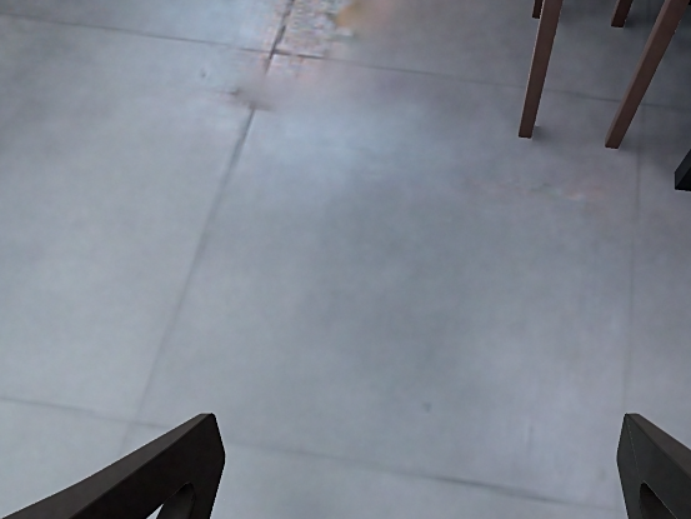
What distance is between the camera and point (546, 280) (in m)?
0.941

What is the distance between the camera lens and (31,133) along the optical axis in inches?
49.89

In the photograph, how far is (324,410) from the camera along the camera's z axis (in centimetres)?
92.2

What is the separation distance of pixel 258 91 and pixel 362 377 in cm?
65.5

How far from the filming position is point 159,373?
1.002 metres

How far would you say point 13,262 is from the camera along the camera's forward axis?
1.144 meters

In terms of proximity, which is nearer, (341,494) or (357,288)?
(341,494)

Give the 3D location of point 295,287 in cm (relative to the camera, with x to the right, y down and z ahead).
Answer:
(-8.1, 5.2, 102.4)

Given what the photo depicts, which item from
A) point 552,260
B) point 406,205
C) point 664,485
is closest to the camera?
point 664,485

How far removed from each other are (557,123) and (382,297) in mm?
512

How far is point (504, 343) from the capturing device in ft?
2.985

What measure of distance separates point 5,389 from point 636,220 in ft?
3.779

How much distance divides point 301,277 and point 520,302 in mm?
400

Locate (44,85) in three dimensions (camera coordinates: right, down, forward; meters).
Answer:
(-0.610, -0.360, 1.317)

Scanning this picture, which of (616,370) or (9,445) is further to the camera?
(9,445)

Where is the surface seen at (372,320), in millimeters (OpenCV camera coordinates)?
(56, 110, 971)

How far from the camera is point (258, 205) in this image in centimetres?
110.8

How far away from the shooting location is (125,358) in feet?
3.362

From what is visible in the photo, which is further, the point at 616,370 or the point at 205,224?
the point at 205,224

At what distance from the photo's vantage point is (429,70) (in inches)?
46.38

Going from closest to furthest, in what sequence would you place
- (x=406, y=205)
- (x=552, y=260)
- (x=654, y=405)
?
(x=654, y=405) → (x=552, y=260) → (x=406, y=205)

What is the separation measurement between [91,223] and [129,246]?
9.5 centimetres

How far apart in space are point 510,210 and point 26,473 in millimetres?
926
